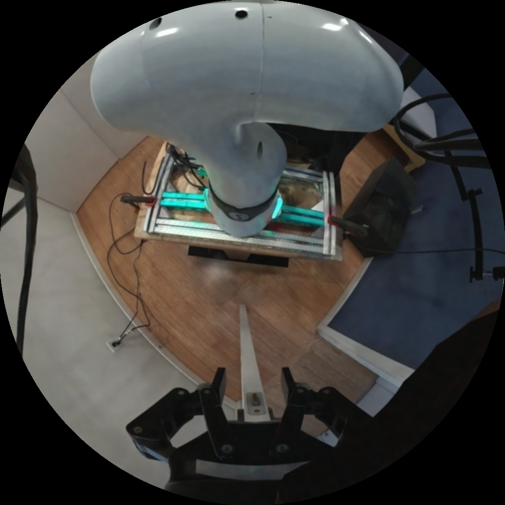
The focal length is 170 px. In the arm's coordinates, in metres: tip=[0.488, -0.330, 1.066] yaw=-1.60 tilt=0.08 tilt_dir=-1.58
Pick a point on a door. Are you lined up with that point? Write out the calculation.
Door: pixel (258, 411)
Where the gripper would land: (240, 288)
Offset right in the picture ≈ 0.010 m
Offset up in the picture ≈ -0.101 m
Picture right, in the arm's axes = (cos(yaw), sin(yaw)) = (cos(-1.60), sin(-1.60)) = (-0.029, -1.000)
Picture up, in the arm's axes = (-sin(yaw), cos(yaw)) = (1.000, -0.029)
Move = offset right × picture right + offset up × picture up = 0.010 × (-0.029, -1.000) + (-0.101) × (1.000, -0.029) = (-0.101, -0.007) m
New position = tip + move = (0.488, -0.330) + (-0.101, -0.007) = (0.387, -0.337) m
Length of the move = √((-0.101)² + (-0.007)²) = 0.101 m
Lined up (within 0.02 m)? 0.101 ≥ 0.02, so no
